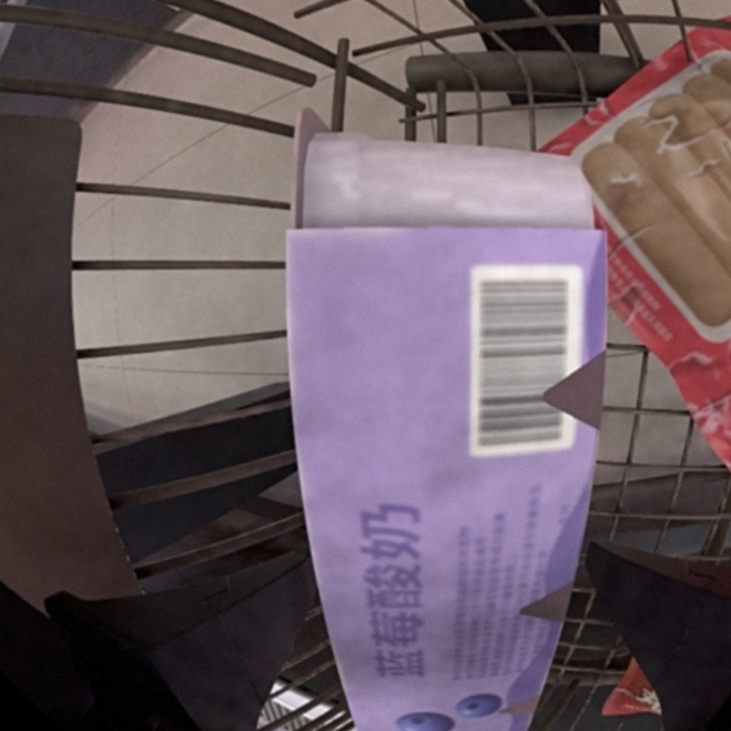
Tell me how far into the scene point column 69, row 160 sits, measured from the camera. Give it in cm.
Roughly 7.4 cm from the viewpoint.

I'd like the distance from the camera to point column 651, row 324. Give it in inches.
Approximately 5.3 in.

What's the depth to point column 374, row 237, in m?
Looks like 0.070 m.

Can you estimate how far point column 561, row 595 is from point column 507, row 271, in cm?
Around 8.4 cm.

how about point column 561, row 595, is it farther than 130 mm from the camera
No

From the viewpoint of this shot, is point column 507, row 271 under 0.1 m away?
Yes

